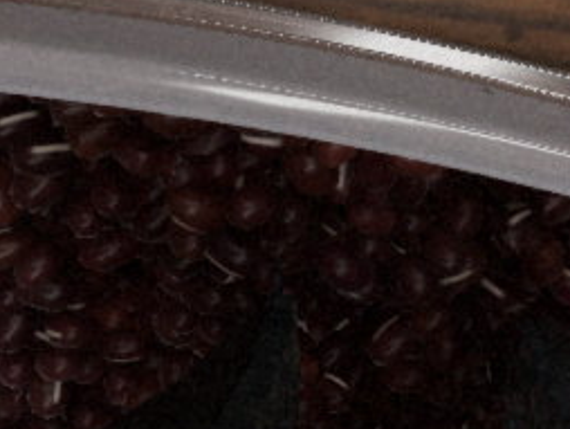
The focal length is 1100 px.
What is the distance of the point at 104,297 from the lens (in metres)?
0.191

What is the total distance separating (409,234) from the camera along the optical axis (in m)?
0.163

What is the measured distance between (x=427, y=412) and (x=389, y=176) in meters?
0.051

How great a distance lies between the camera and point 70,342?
0.582 ft

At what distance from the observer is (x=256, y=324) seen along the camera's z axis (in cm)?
15.3

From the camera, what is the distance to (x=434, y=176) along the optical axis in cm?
15.2

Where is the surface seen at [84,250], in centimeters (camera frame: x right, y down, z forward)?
(-3.0, 0.5, 16.8)

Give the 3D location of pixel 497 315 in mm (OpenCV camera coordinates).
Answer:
(32, 15, 163)

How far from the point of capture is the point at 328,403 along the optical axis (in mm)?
180

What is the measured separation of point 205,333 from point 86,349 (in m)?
0.026

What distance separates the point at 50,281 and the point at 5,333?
12 mm

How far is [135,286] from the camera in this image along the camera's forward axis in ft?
0.633

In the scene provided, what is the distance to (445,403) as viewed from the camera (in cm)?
17.3
